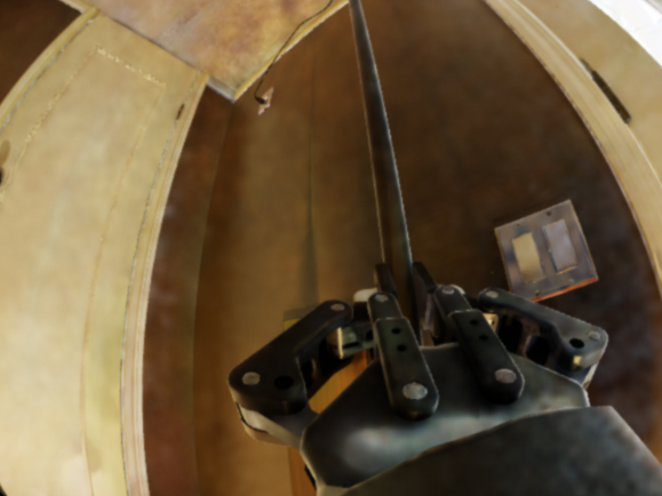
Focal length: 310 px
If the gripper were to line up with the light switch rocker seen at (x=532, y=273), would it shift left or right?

Right

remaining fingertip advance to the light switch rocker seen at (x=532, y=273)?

Around 14.8 cm

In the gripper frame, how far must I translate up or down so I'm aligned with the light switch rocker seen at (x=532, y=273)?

7.8 cm down

